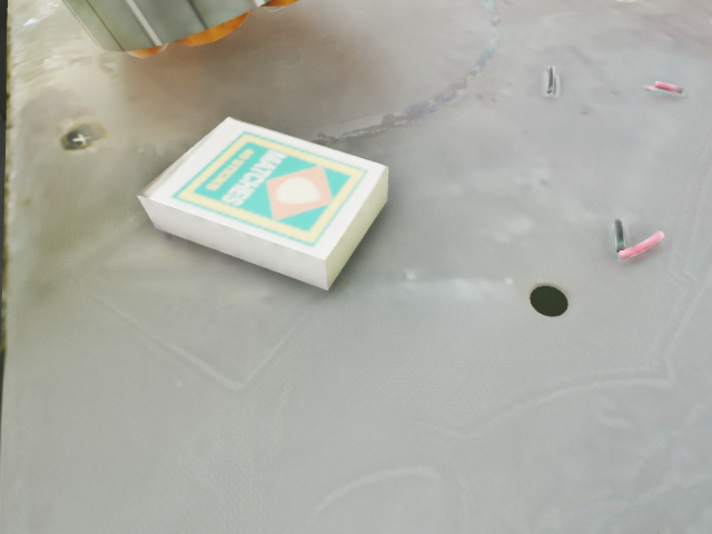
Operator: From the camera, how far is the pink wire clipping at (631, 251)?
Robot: 13.6 cm from the camera.
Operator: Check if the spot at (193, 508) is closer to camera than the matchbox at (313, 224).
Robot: Yep
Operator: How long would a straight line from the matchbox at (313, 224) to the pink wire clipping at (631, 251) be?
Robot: 7.8 cm or so.
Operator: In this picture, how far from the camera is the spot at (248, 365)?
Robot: About 12.3 cm.
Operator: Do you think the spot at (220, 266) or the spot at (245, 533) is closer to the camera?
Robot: Pretty sure it's the spot at (245, 533).
